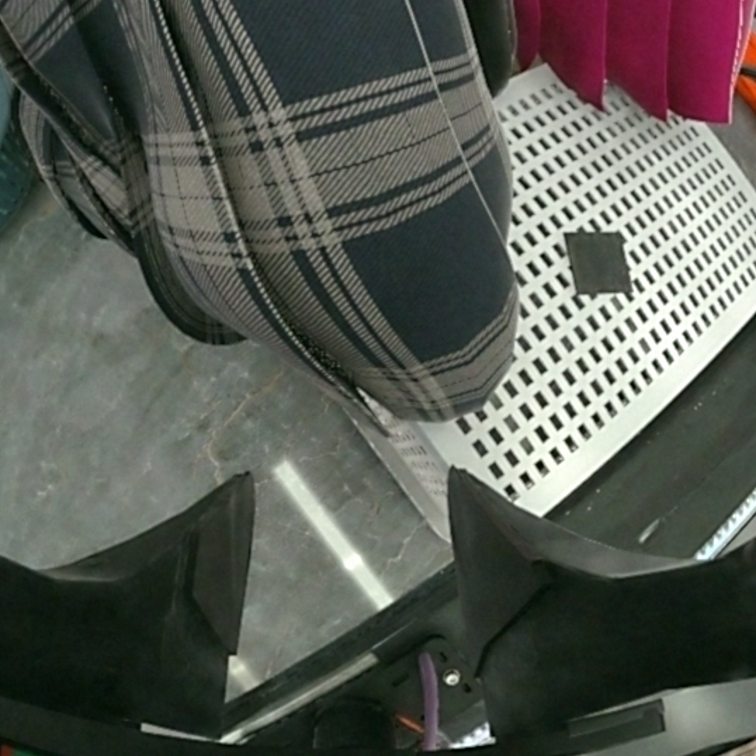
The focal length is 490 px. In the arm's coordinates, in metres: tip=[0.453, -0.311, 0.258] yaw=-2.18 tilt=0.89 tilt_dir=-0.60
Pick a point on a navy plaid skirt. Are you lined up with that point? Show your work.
Navy plaid skirt: at (250, 9)
Where the gripper would land if it went straight down: (355, 444)
Offset right in the image ≈ -0.016 m
Offset up in the image ≈ 0.091 m
Image right, in the arm's axes = (cos(yaw), sin(yaw)) = (cos(-2.18), sin(-2.18)) = (-0.572, -0.820)
Image up, in the arm's axes = (-sin(yaw), cos(yaw)) = (0.820, -0.572)
Move = offset right × image right + offset up × image up = -0.016 × (-0.572, -0.820) + 0.091 × (0.820, -0.572) = (0.084, -0.039) m
New position = tip + move = (0.453, -0.311) + (0.084, -0.039) = (0.537, -0.350) m
Length of the move = √(0.084² + (-0.039)²) = 0.093 m
Lined up (within 0.02 m)? 0.093 ≥ 0.02, so no
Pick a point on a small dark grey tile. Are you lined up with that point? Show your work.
Small dark grey tile: at (597, 262)
Where the gripper would land if it went straight down: (355, 444)
Offset right in the image ≈ 0.135 m
Offset up in the image ≈ 0.099 m
Image right, in the arm's axes = (cos(yaw), sin(yaw)) = (cos(-2.18), sin(-2.18)) = (-0.572, -0.820)
Image up, in the arm's axes = (-sin(yaw), cos(yaw)) = (0.820, -0.572)
Move = offset right × image right + offset up × image up = 0.135 × (-0.572, -0.820) + 0.099 × (0.820, -0.572) = (0.004, -0.167) m
New position = tip + move = (0.453, -0.311) + (0.004, -0.167) = (0.457, -0.478) m
Length of the move = √(0.004² + (-0.167)²) = 0.167 m
Lined up (within 0.02 m)? 0.167 ≥ 0.02, so no
